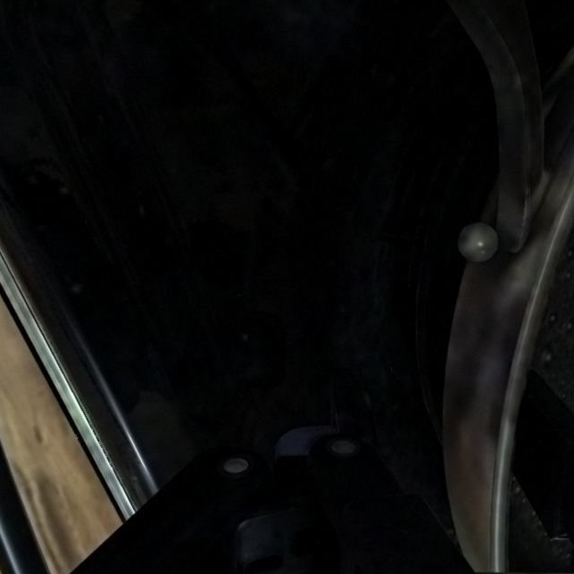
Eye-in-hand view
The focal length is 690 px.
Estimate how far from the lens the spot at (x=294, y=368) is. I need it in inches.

The camera is 6.9 inches from the spot at (x=294, y=368).

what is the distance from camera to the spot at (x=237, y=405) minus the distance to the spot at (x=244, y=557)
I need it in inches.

2.3 inches farther.

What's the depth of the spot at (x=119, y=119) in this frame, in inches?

It's about 5.4 inches away.

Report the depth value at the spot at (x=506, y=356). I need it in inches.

Roughly 5.3 inches from the viewpoint.

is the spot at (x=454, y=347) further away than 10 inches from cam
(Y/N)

N

